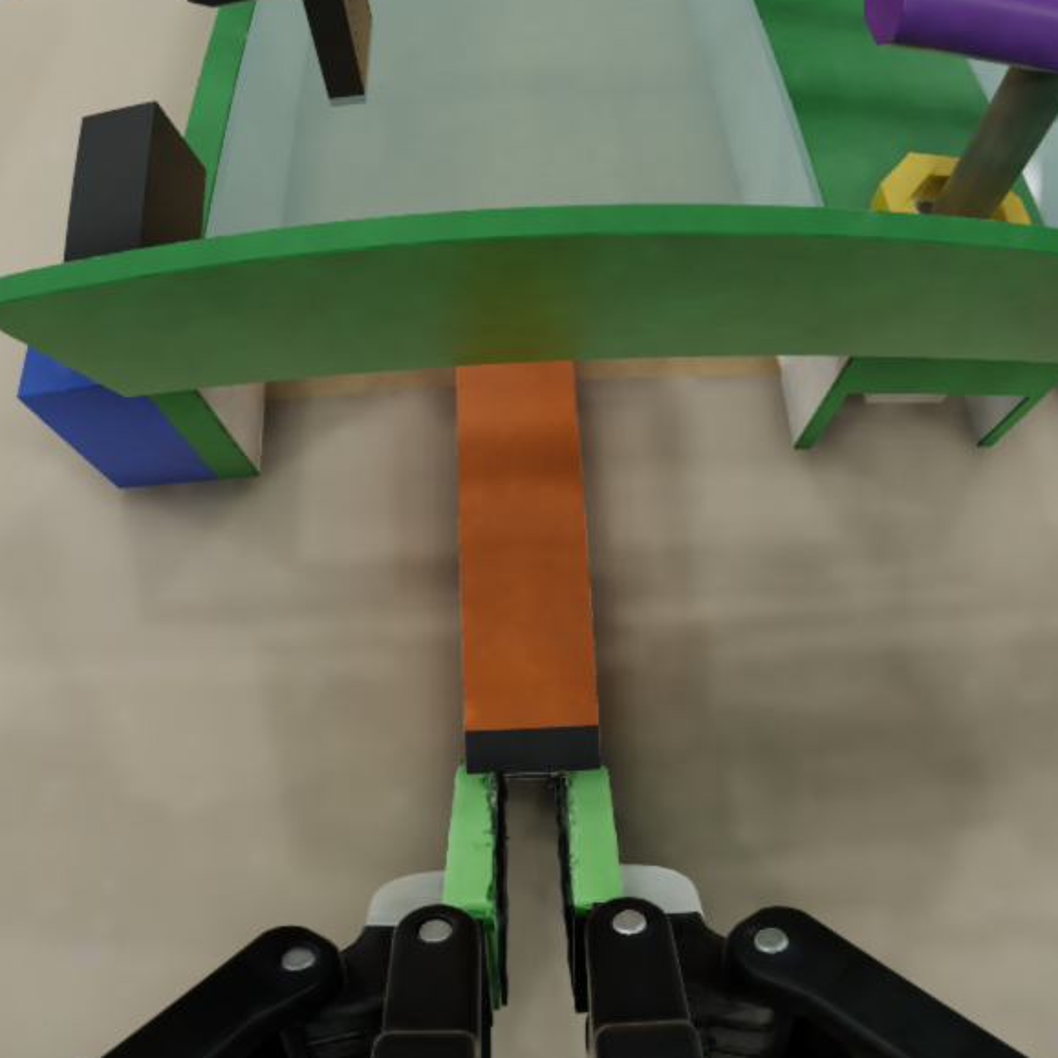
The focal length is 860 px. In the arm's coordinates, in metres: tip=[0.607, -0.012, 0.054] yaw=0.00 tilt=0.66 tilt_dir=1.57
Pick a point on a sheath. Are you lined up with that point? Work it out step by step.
Sheath: at (542, 683)
Going straight down, the gripper lands at: (532, 816)
Gap right in the picture ≈ 0.003 m
Gap up in the picture ≈ 0.023 m
Picture right, in the arm's axes = (cos(yaw), sin(yaw)) = (cos(0.00), sin(0.00)) = (1.000, 0.000)
Picture up, in the arm's axes = (-sin(yaw), cos(yaw)) = (0.000, 1.000)
Move = gap right × picture right + gap up × picture up = 0.003 × (1.000, 0.000) + 0.023 × (0.000, 1.000) = (0.003, 0.023) m
Target = tip + move = (0.607, -0.012) + (0.003, 0.023) = (0.610, 0.011) m
Distance to move = √(0.003² + 0.023²) = 0.023 m
Lined up (within 0.02 m)? 0.023 ≥ 0.02, so no
